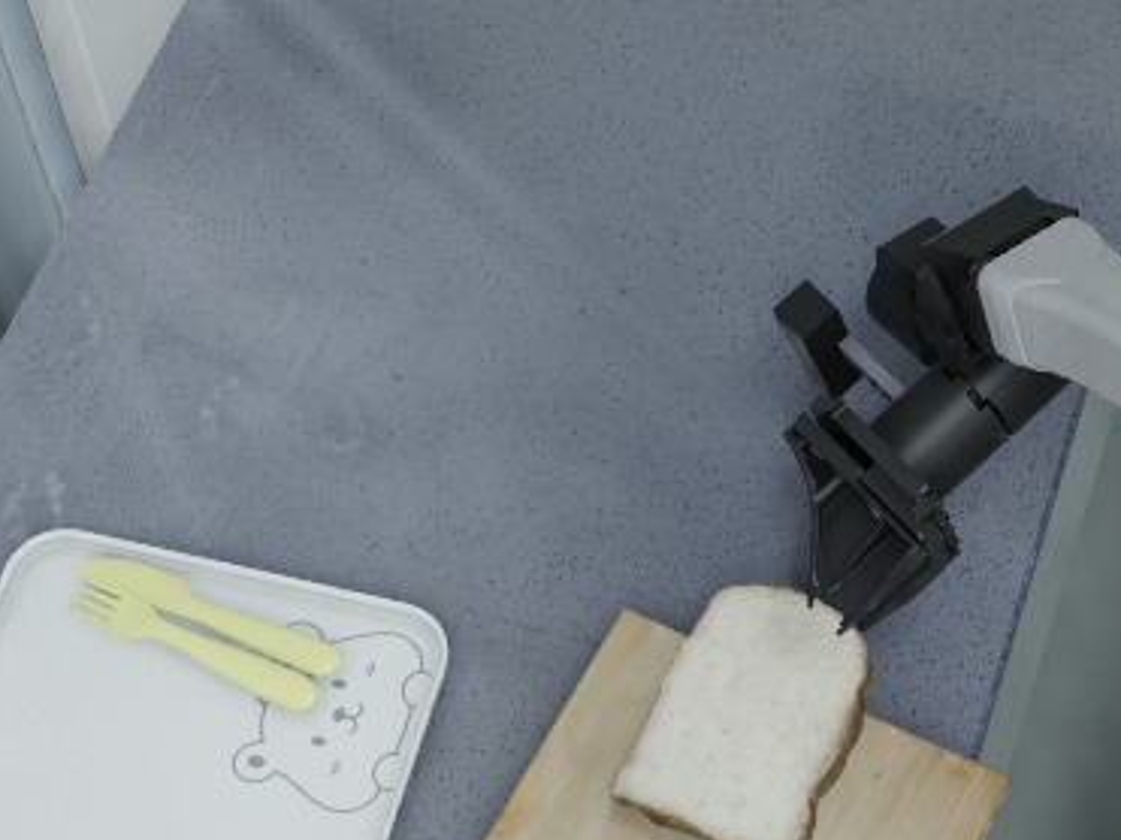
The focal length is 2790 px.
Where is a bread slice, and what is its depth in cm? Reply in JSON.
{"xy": [787, 672], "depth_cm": 144.6}
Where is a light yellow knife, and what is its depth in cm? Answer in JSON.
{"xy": [161, 590], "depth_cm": 156.6}
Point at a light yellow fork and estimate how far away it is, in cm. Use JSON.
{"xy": [225, 660], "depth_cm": 154.1}
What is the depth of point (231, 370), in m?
1.650
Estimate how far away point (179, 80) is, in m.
1.756
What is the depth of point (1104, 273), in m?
1.342
